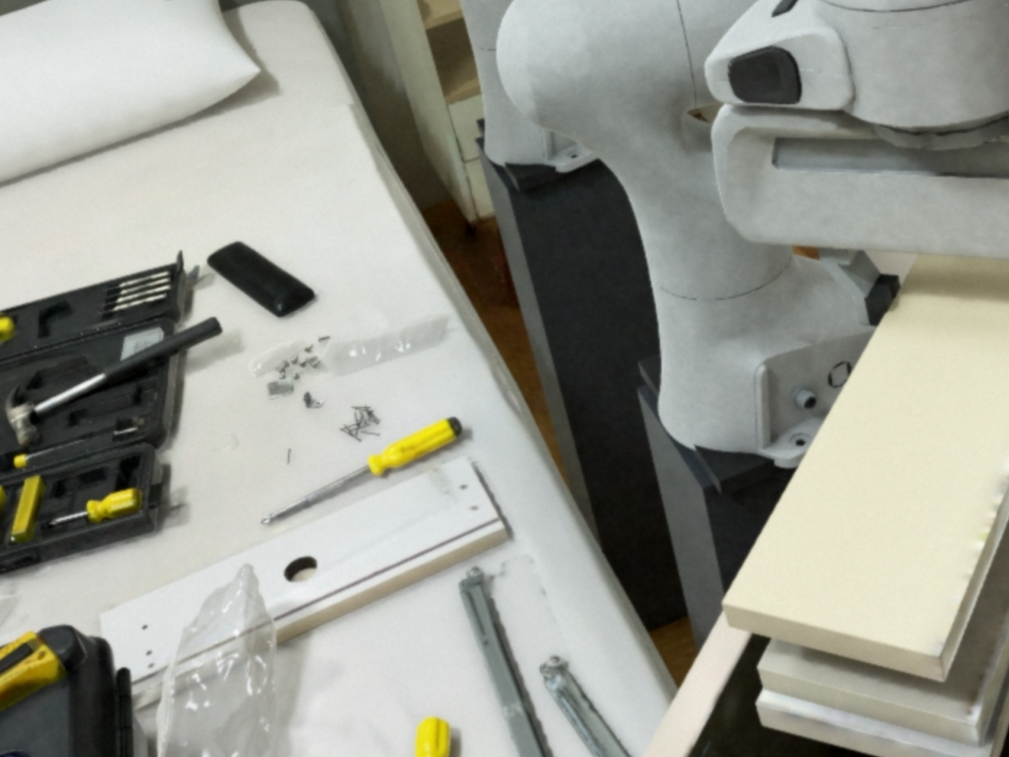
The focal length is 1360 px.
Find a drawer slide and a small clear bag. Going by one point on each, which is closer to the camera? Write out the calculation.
Drawer slide: at (500, 660), depth ≈ 104.9 cm
Small clear bag: at (401, 340), depth ≈ 144.3 cm
Depths: 104.9 < 144.3
Answer: drawer slide
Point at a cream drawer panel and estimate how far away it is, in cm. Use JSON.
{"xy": [940, 439], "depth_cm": 50.3}
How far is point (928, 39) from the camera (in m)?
0.460
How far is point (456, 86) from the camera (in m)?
2.408
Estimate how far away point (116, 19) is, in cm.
211.1
